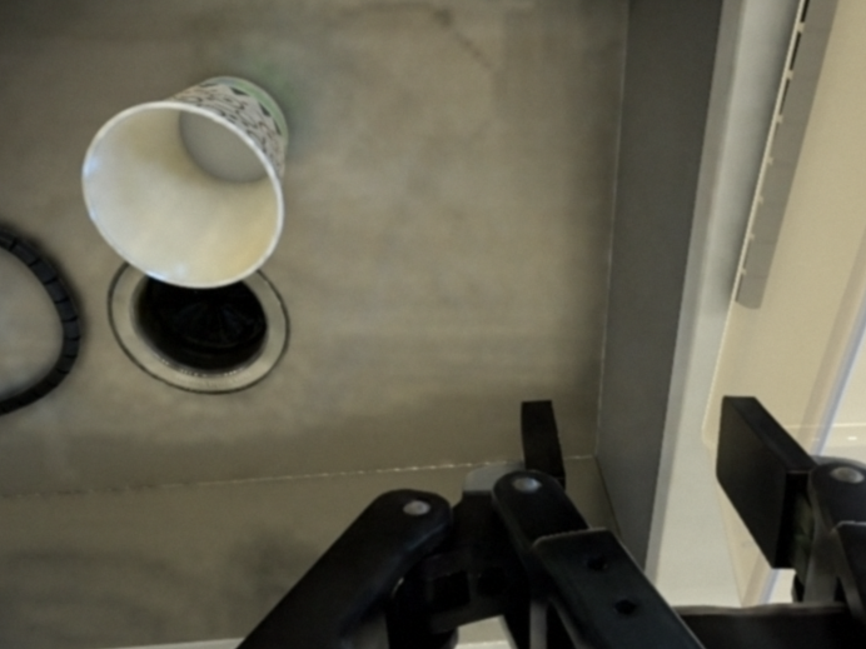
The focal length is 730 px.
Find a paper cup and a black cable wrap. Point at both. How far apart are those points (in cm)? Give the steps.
Paper cup: at (214, 218), depth ≈ 40.4 cm
Black cable wrap: at (38, 268), depth ≈ 45.3 cm
Offset in the image plane ≈ 13.0 cm
Depth offset = 45.3 - 40.4 = 4.9 cm
Total distance = √(offset in the image plane² + depth offset²) = √(13.0² + 4.9²) = 13.9 cm
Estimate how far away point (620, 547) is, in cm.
9.8
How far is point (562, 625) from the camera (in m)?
0.10
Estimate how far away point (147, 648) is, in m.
0.44
